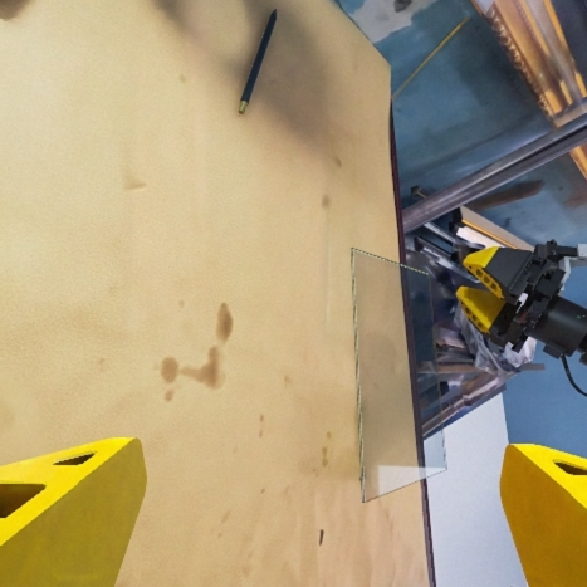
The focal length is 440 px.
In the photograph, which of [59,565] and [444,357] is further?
[444,357]

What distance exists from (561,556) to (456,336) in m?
0.929

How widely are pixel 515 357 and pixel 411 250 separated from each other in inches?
22.64

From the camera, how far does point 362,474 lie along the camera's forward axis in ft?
1.451

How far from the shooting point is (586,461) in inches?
3.06

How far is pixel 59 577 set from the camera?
7.1cm

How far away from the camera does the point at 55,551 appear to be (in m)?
0.069

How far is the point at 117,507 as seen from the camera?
0.287 ft

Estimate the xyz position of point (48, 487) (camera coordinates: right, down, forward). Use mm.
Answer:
(-38, 29, 73)

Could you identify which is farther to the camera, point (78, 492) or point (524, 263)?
point (524, 263)

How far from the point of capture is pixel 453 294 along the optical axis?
171.6 cm

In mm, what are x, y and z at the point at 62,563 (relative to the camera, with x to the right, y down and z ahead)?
(-34, 40, 71)

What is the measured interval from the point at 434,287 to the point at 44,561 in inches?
65.51

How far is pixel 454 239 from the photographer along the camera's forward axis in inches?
42.29

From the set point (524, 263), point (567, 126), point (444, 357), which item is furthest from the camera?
point (444, 357)

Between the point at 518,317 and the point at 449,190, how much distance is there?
12.45 inches

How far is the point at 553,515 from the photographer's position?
0.239ft

